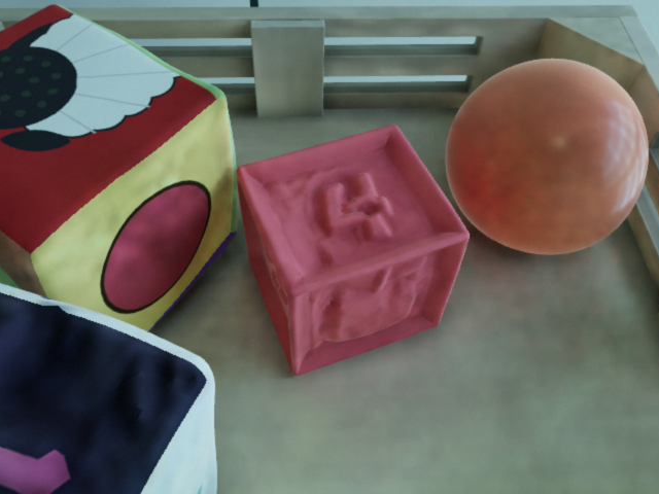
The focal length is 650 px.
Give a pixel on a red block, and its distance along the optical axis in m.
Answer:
[342, 259], 0.197 m

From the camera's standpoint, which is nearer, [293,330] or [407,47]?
[293,330]

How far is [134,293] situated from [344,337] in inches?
2.75

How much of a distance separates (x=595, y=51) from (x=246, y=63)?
14.7cm

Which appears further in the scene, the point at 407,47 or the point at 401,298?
the point at 407,47

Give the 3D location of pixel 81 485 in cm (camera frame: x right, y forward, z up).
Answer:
(-4.8, 12.6, -4.6)

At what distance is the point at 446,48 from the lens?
0.293m

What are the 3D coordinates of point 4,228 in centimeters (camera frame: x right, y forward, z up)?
(-8.2, 16.5, 0.5)

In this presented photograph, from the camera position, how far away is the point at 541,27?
0.918 ft

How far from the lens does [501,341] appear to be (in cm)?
23.7

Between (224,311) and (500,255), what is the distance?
0.111 meters

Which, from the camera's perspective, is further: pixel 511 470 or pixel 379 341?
pixel 379 341

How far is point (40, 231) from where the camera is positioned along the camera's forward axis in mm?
166

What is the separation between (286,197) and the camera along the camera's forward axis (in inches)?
8.33

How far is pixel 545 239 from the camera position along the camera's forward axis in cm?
22.7

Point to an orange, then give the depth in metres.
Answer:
[543,185], 0.214 metres

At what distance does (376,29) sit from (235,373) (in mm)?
154

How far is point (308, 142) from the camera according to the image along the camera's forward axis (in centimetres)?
29.7

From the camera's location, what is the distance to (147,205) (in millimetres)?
189
